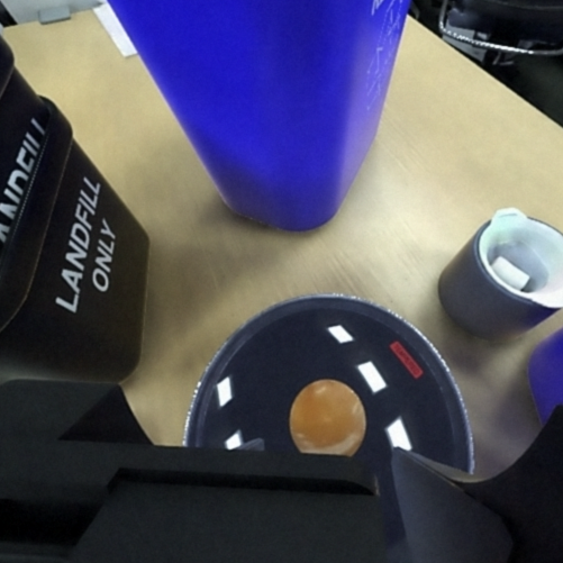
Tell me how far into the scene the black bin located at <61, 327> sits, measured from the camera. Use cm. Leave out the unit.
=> 20.7
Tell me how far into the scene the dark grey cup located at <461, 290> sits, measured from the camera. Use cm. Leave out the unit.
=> 24.9
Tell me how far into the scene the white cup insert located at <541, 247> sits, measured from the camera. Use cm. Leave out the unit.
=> 22.9
